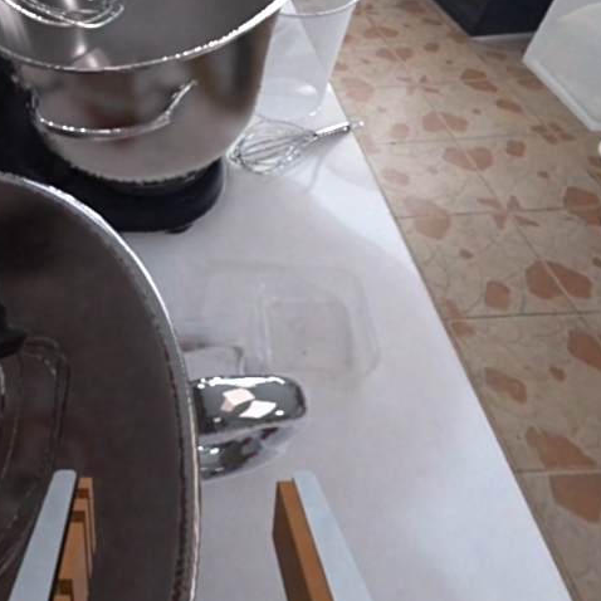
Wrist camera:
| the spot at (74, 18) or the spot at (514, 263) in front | The spot at (74, 18). |
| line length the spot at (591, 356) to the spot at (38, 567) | 1444 millimetres. |
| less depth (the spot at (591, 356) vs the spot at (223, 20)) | The spot at (223, 20). |
